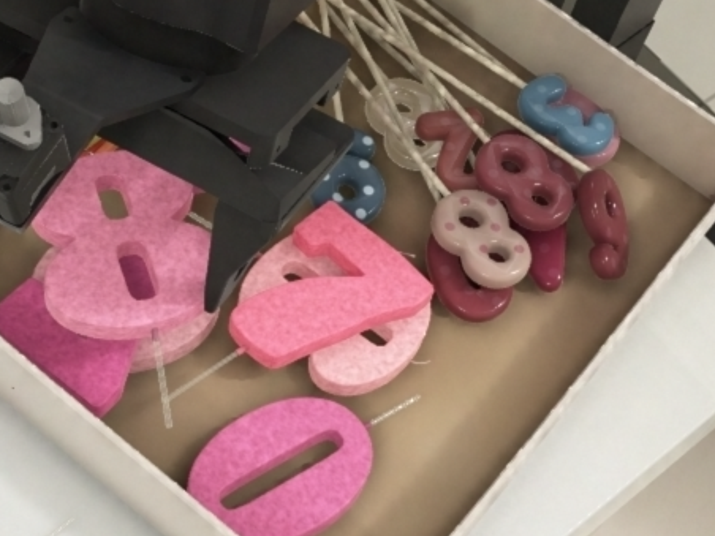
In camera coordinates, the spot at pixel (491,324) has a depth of 0.54 meters.
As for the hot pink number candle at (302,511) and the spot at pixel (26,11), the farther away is the hot pink number candle at (302,511).
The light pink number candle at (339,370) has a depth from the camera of 0.50 meters.
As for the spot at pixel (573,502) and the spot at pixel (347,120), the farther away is the spot at pixel (347,120).
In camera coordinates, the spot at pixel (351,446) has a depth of 0.49 meters.
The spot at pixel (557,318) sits 0.55 meters from the camera.
